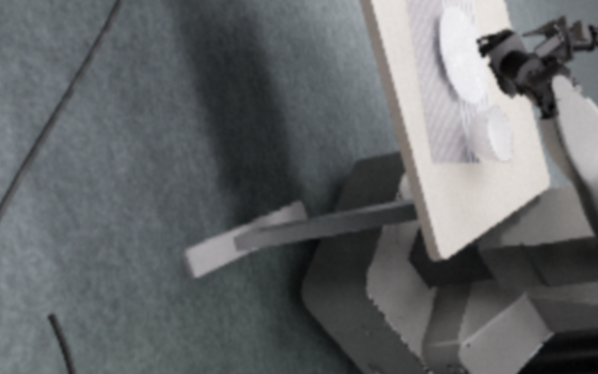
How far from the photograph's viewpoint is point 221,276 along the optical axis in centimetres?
213.4

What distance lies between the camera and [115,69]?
78.39 inches

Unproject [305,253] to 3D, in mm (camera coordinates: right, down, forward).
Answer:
(22, 168, 2387)

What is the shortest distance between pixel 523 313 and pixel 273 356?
0.623 m

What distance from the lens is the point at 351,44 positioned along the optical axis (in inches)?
107.07

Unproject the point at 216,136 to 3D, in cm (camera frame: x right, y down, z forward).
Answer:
(-18.6, -11.8, 219.8)

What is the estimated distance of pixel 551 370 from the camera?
2.707m

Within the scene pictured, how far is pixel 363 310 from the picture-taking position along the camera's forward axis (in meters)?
2.186

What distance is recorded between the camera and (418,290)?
7.575 ft

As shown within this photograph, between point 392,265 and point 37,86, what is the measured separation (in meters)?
0.902

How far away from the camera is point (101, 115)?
6.375 feet

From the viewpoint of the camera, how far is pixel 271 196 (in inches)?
91.25

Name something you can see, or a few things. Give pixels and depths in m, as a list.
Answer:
- white plate (475, 88): 1.881 m
- white bowl (498, 150): 1.858 m
